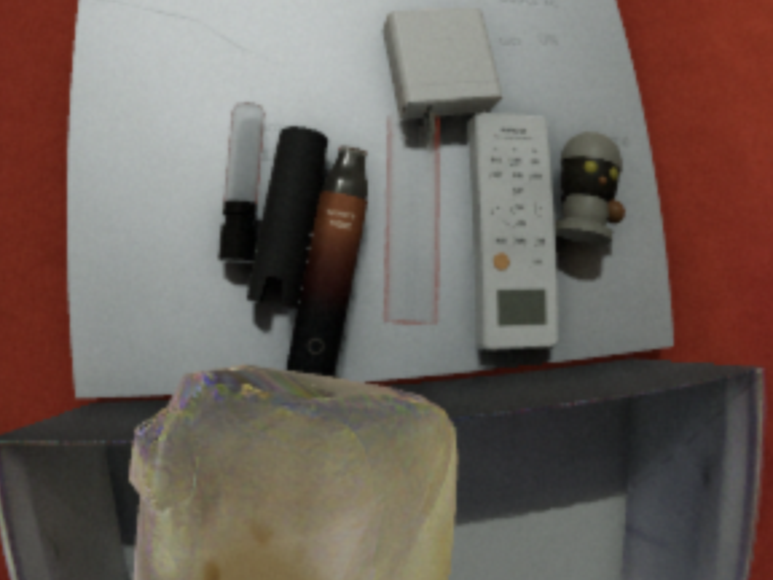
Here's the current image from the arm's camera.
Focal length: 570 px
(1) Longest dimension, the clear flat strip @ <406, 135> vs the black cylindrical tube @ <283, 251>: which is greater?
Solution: The clear flat strip.
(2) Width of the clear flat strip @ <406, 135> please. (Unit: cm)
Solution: 2.7 cm.
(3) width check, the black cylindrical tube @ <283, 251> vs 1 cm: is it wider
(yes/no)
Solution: Yes.
